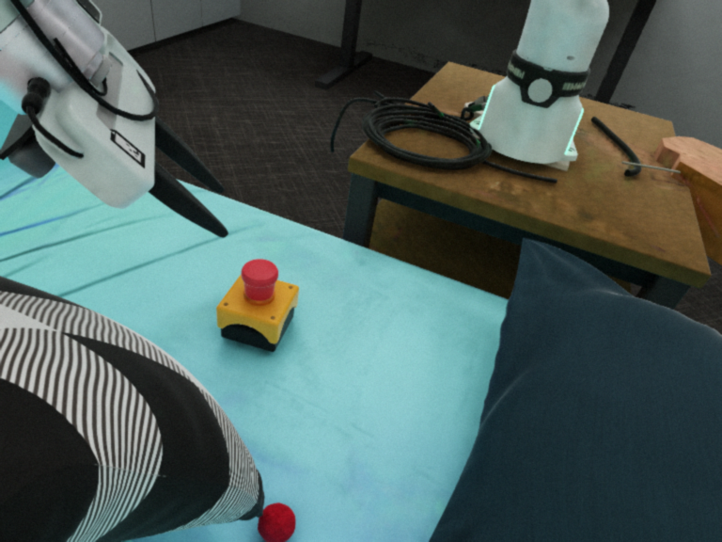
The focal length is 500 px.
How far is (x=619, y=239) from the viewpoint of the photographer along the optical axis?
68.3 cm

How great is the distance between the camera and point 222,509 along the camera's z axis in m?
0.31

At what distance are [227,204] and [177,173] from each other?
1.01 m

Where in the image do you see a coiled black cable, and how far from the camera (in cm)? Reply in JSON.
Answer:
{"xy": [481, 150], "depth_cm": 82.5}

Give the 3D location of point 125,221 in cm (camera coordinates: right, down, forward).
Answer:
(-35.2, -7.4, 74.5)

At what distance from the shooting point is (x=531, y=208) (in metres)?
0.71

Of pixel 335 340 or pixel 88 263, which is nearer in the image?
pixel 335 340

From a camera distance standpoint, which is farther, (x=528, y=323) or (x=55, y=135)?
(x=528, y=323)

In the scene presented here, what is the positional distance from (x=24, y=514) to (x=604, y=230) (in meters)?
0.71

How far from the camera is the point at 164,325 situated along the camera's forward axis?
0.60 metres

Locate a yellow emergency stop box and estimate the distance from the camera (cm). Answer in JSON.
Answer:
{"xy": [264, 304], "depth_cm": 57.4}

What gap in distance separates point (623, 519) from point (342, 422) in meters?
0.28

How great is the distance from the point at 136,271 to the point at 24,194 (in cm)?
26.1

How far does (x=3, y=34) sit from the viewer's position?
0.32 metres

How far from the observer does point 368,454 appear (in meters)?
0.51

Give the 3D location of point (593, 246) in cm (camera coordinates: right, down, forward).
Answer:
(32.1, -3.4, 68.6)

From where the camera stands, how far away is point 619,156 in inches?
35.65

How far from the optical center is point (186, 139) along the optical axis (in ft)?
6.25

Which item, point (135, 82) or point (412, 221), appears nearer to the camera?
point (135, 82)
